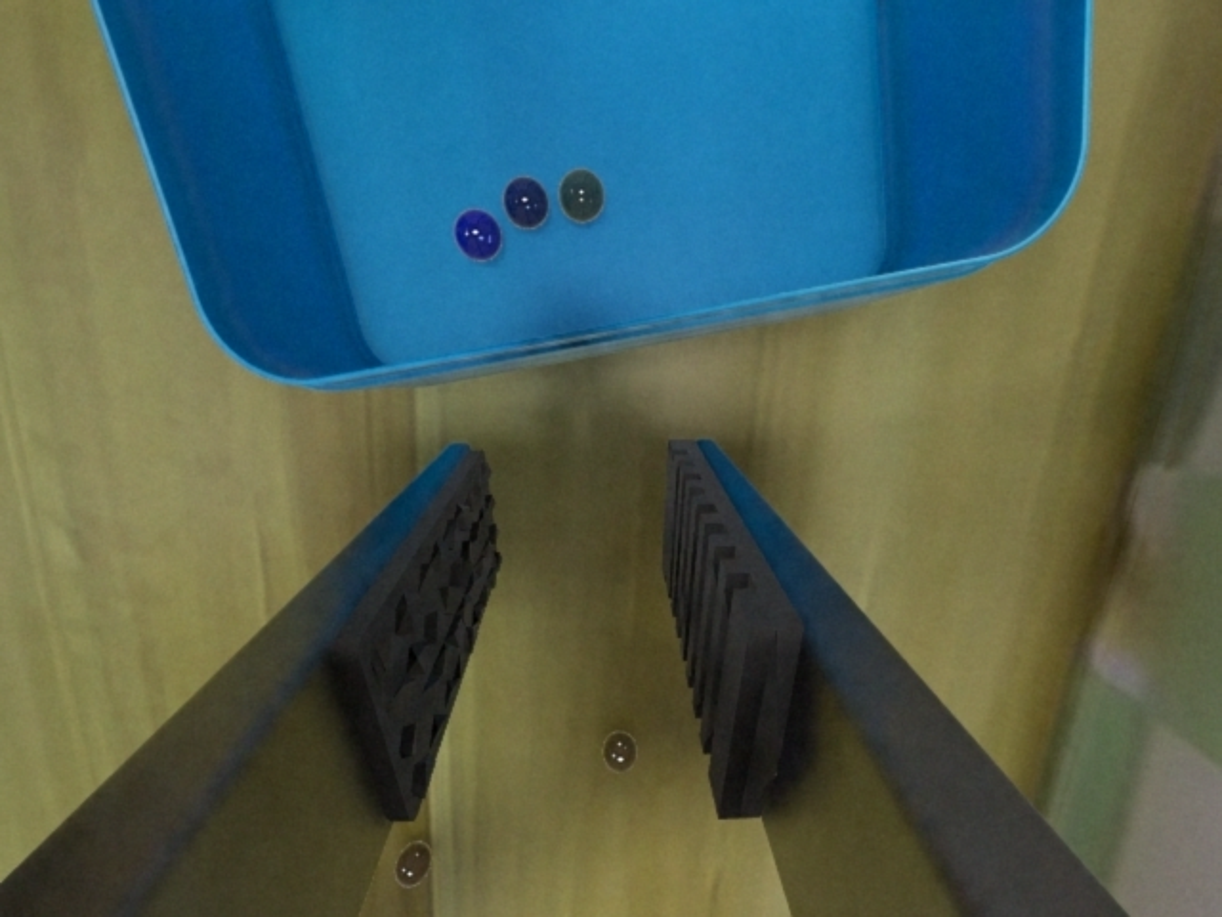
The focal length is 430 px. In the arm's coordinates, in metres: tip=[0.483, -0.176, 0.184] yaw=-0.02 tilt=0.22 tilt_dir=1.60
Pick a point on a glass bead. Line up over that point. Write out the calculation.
Glass bead: at (585, 197)
Spot straight below the gripper: (594, 435)
Error right in the picture: about -0.001 m
Error up in the picture: about 0.075 m
Picture right, in the arm's axes = (cos(yaw), sin(yaw)) = (cos(-0.02), sin(-0.02)) = (1.000, -0.020)
Picture up, in the arm's axes = (-sin(yaw), cos(yaw)) = (0.020, 1.000)
Move = error right * picture right + error up * picture up = -0.001 * (1.000, -0.020) + 0.075 * (0.020, 1.000) = (0.001, 0.075) m
Goal = tip + move = (0.483, -0.176) + (0.001, 0.075) = (0.484, -0.101) m
Length of the move = sqrt(0.001^2 + 0.075^2) = 0.075 m
Lined up before moving (within 0.02 m)? 0.075 >= 0.02, so no
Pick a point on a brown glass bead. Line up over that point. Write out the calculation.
Brown glass bead: at (421, 853)
Spot straight below the gripper: (594, 435)
Error right in the picture: about -0.078 m
Error up in the picture: about -0.179 m
Picture right, in the arm's axes = (cos(yaw), sin(yaw)) = (cos(-0.02), sin(-0.02)) = (1.000, -0.020)
Picture up, in the arm's axes = (-sin(yaw), cos(yaw)) = (0.020, 1.000)
Move = error right * picture right + error up * picture up = -0.078 * (1.000, -0.020) + (-0.179) * (0.020, 1.000) = (-0.082, -0.177) m
Goal = tip + move = (0.483, -0.176) + (-0.082, -0.177) = (0.401, -0.353) m
Length of the move = sqrt((-0.082)^2 + (-0.177)^2) = 0.195 m
Lined up before moving (within 0.02 m)? 0.195 >= 0.02, so no
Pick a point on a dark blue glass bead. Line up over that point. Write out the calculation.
Dark blue glass bead: at (526, 214)
Spot straight below the gripper: (594, 435)
Error right in the picture: about -0.019 m
Error up in the picture: about 0.071 m
Picture right, in the arm's axes = (cos(yaw), sin(yaw)) = (cos(-0.02), sin(-0.02)) = (1.000, -0.020)
Picture up, in the arm's axes = (-sin(yaw), cos(yaw)) = (0.020, 1.000)
Move = error right * picture right + error up * picture up = -0.019 * (1.000, -0.020) + 0.071 * (0.020, 1.000) = (-0.018, 0.071) m
Goal = tip + move = (0.483, -0.176) + (-0.018, 0.071) = (0.465, -0.105) m
Length of the move = sqrt((-0.018)^2 + 0.071^2) = 0.073 m
Lined up before moving (within 0.02 m)? 0.073 >= 0.02, so no
